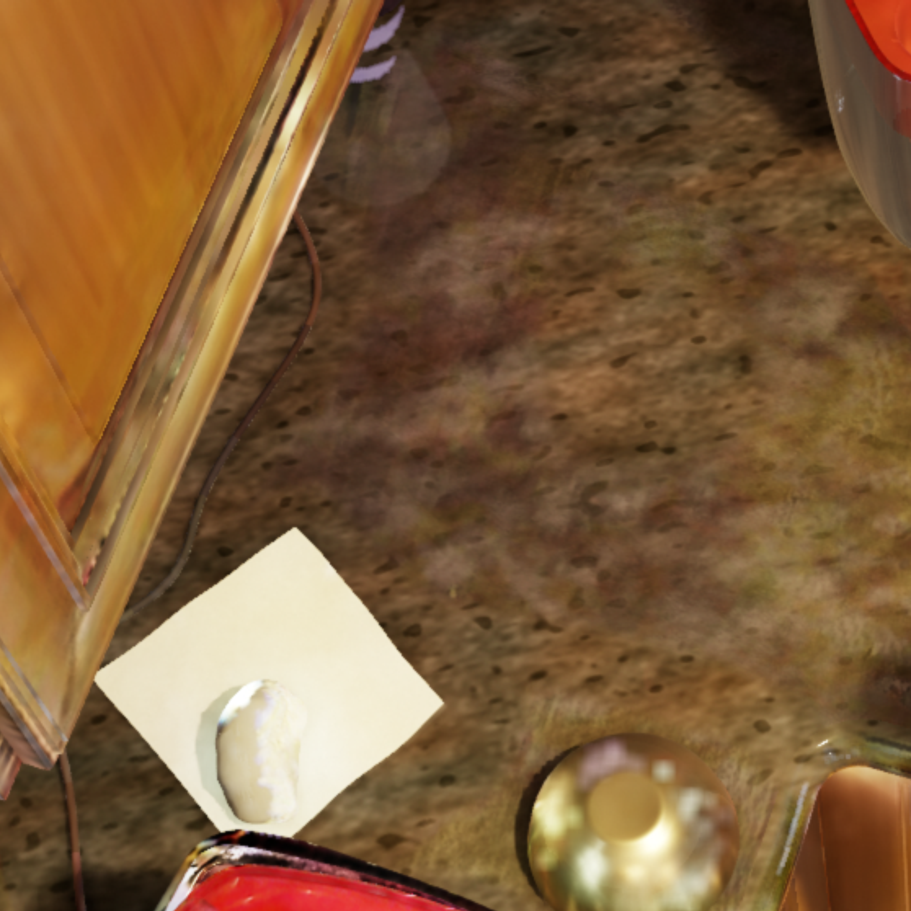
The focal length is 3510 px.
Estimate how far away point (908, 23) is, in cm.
207.8
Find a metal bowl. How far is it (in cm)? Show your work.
Location: (675, 822)
Edges: (527, 836), (739, 836)
Size in pixels = 739 − 527 = 212 px
True size ≈ 12.0 cm
Depth = focal length × true size ÷ size in pixels = 3510 × 12.0 ÷ 212 = 198.7 cm
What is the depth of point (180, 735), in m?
2.046
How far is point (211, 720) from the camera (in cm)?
204.9
